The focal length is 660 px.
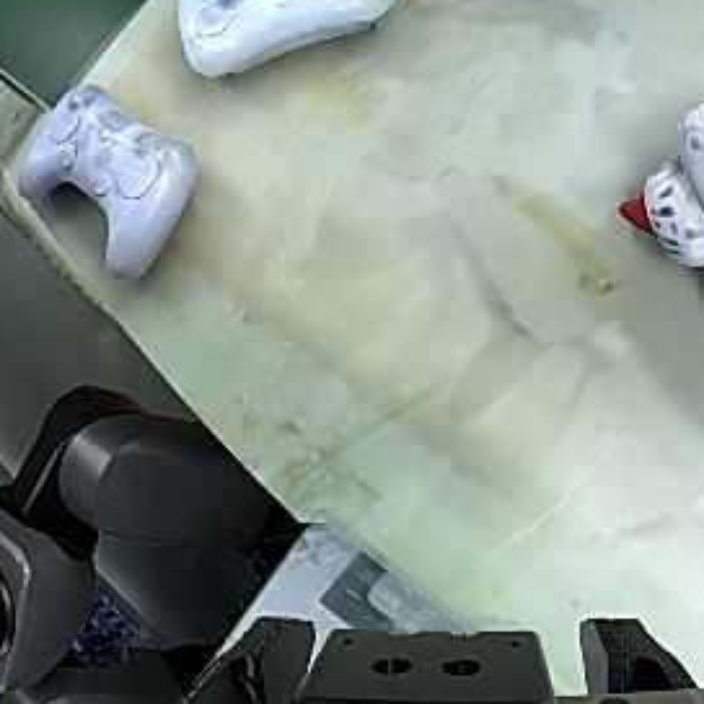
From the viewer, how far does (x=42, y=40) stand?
40.8 centimetres

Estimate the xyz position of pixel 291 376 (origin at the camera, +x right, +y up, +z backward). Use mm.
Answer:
(-27, -11, -297)

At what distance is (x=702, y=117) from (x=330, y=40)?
0.606ft

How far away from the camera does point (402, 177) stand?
11.52 inches

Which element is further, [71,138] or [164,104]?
[164,104]

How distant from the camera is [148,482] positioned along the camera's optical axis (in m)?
0.448

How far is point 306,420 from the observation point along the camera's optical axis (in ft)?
0.962

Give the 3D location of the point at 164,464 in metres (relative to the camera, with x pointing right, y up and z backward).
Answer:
(-0.134, -0.075, -0.452)

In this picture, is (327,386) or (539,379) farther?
(327,386)

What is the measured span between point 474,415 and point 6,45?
0.431 m

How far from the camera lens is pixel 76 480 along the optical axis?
1.422ft

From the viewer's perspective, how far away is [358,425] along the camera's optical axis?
0.287 meters

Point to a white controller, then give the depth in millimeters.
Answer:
(278,1), 285 millimeters

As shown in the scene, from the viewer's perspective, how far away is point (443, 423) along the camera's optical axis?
10.90 inches

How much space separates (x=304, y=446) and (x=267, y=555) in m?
0.837

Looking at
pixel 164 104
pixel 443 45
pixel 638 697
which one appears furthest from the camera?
pixel 164 104

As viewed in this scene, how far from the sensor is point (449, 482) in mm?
274

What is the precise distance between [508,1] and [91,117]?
208 mm
